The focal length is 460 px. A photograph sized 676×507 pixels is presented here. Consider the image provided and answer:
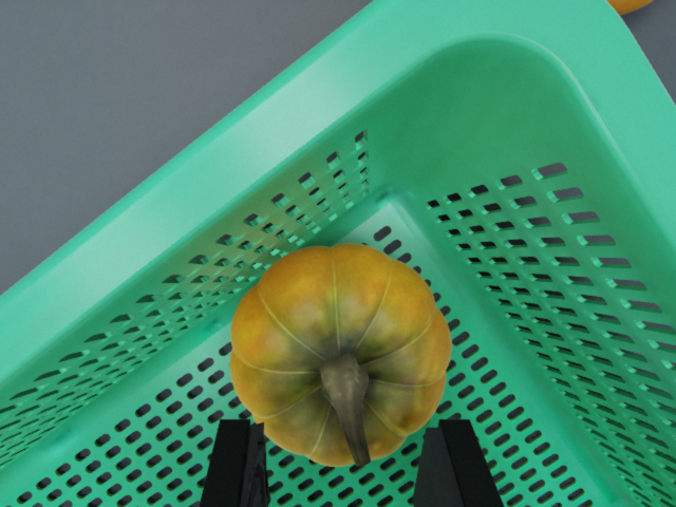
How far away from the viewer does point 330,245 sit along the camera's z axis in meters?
0.194

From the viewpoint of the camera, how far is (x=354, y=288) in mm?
146

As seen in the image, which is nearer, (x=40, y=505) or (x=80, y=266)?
(x=80, y=266)

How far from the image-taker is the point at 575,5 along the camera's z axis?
0.291 ft

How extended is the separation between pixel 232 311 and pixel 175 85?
3.77 inches

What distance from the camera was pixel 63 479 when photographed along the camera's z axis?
203mm

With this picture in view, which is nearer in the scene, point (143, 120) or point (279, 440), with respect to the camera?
point (279, 440)

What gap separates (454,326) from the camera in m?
0.206

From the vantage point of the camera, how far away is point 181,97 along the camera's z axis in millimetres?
184

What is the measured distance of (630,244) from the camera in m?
0.108

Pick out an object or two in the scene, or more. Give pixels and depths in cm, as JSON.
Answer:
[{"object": "green plastic basket", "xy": [49, 356], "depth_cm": 9.9}, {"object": "orange pumpkin", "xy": [350, 311], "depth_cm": 14.5}]

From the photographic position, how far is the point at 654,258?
0.104 meters

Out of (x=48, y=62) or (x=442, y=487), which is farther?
(x=48, y=62)

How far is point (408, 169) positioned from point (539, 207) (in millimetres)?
51

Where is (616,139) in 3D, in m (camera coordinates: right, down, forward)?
(0.054, -0.022, 0.093)

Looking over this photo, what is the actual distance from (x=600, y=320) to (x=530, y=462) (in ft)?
0.351

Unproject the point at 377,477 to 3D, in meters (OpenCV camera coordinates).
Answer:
(0.018, 0.102, 0.211)

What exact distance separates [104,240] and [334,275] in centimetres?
7.6
